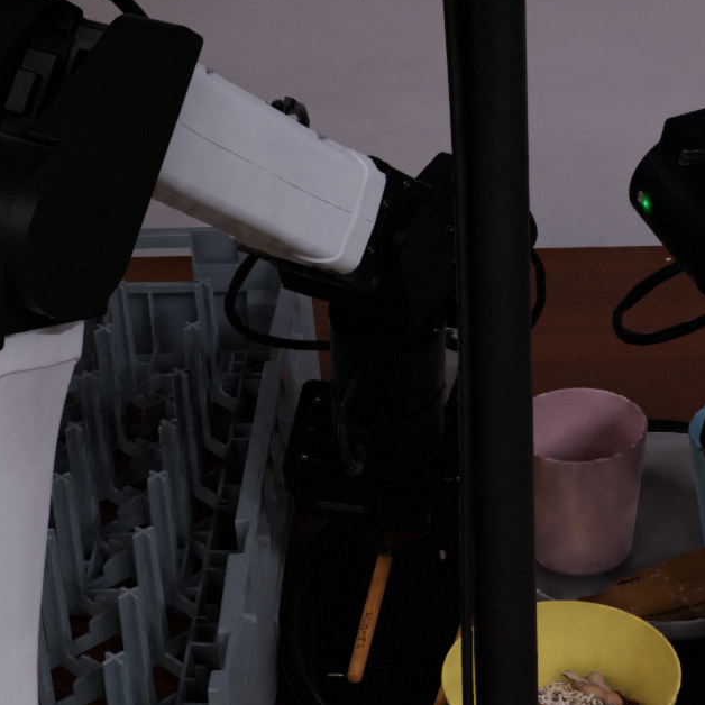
What's the distance to the wooden chopstick at 382,565 from the camera position? -> 132 centimeters
Of the surface at 231,74 and the surface at 454,88, which lies nearer to the camera? -> the surface at 454,88
Work out whether the surface at 479,75 or the surface at 675,676 is the more distant one. -> the surface at 675,676
